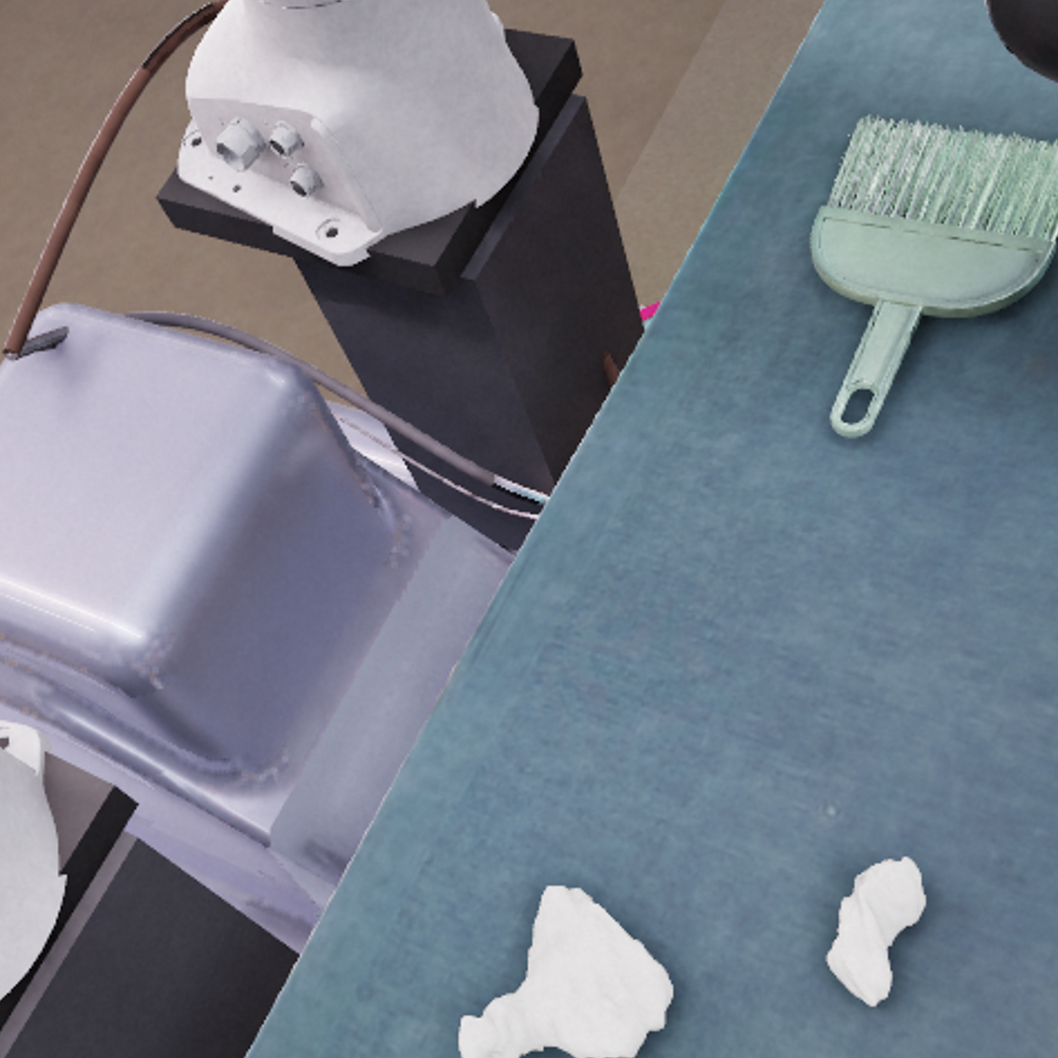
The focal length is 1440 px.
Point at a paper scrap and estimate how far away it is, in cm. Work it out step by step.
Pixel: (886, 895)
Opposite edges: (848, 988), (902, 859)
Span in the image = sqrt((902 - 848)**2 + (988 - 859)**2) = 140 px
True span ~ 5.6 cm
Depth = focal length * true span / span in the image = 1440 * 5.6 / 140 = 57.6 cm
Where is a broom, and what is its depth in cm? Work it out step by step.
Pixel: (915, 260)
Opposite edges: (814, 224), (1003, 307)
Span in the image = sqrt((1003 - 814)**2 + (307 - 224)**2) = 206 px
True span ~ 10.8 cm
Depth = focal length * true span / span in the image = 1440 * 10.8 / 206 = 75.5 cm
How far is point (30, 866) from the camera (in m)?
0.678
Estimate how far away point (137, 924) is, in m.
0.745
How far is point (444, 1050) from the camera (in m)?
0.628
